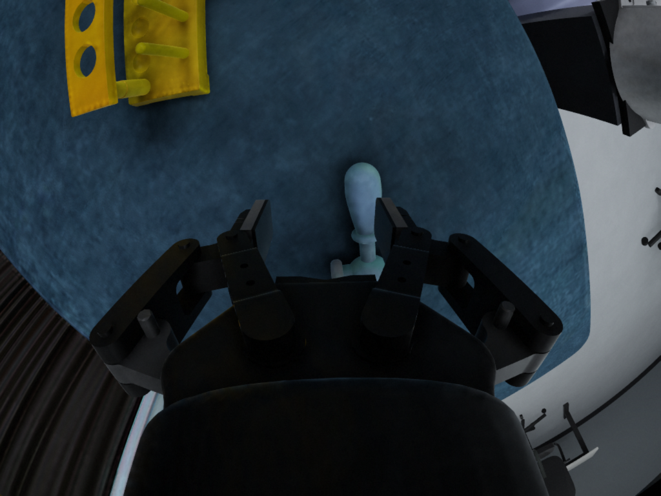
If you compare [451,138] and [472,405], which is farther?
[451,138]

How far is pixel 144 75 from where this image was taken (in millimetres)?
185

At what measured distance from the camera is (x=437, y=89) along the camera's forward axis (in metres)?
0.22

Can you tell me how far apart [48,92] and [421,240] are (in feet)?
1.24

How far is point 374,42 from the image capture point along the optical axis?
0.651 feet

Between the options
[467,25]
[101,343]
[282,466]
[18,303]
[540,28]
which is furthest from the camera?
[18,303]

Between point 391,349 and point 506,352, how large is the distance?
3.7 centimetres

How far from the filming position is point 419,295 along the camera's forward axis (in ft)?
0.24

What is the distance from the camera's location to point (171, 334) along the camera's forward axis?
0.08 meters

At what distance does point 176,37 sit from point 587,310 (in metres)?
0.68

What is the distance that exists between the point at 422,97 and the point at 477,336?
21.2cm

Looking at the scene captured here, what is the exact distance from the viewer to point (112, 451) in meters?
0.33

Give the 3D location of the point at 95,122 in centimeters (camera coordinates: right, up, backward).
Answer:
(-23.1, 12.3, -21.0)

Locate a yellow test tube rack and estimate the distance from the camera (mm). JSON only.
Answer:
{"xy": [163, 34], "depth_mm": 169}

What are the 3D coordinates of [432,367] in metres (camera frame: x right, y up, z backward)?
(0.023, -0.027, -0.060)

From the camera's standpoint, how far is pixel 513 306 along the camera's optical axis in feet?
0.24

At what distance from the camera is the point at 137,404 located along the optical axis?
42.4cm

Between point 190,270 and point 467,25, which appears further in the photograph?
point 467,25
